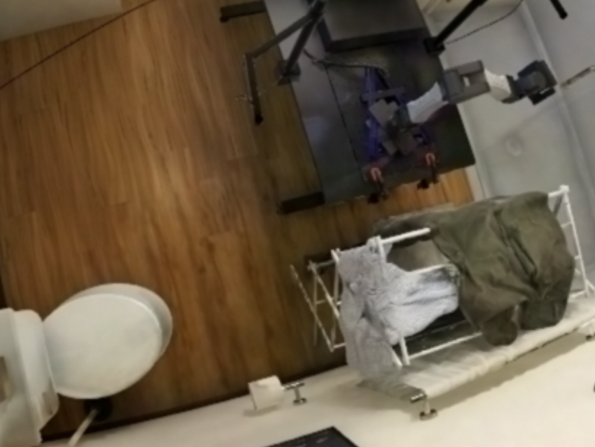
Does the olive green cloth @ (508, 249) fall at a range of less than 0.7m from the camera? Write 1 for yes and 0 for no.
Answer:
0
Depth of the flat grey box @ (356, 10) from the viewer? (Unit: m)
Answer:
The flat grey box @ (356, 10) sits about 1.79m away.
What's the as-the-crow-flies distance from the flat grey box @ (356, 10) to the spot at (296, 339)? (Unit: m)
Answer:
Just about 1.43m.
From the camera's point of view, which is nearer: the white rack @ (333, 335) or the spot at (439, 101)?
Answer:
The spot at (439, 101) is closer.
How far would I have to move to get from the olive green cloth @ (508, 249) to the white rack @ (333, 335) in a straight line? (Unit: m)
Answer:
0.80m
